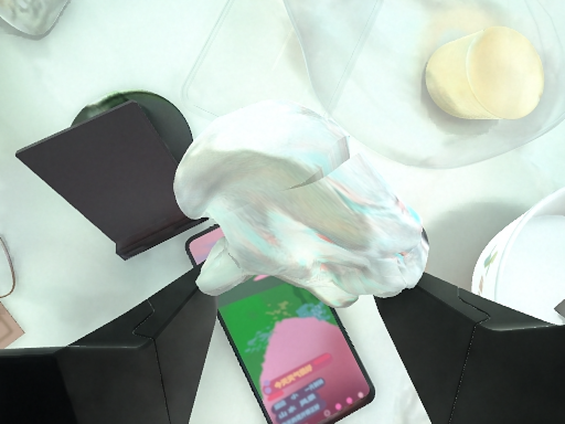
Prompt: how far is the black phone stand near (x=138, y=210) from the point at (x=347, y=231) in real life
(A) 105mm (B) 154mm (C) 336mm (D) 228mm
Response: B

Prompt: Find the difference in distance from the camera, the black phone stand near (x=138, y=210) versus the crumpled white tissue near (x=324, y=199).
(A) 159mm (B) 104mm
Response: B

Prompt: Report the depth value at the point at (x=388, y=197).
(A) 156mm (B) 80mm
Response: B

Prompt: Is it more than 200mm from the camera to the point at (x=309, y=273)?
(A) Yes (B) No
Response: B

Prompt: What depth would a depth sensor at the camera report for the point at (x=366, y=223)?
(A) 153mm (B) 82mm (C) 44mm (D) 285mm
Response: B

